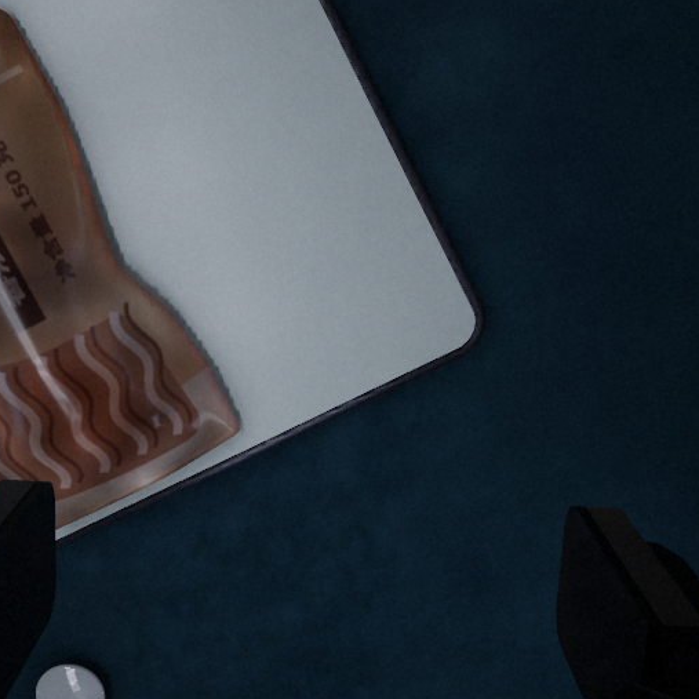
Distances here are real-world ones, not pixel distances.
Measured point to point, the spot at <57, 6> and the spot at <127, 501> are 0.188 meters apart.
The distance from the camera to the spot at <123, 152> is 0.354 meters.
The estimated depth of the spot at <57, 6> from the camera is 0.341 meters.
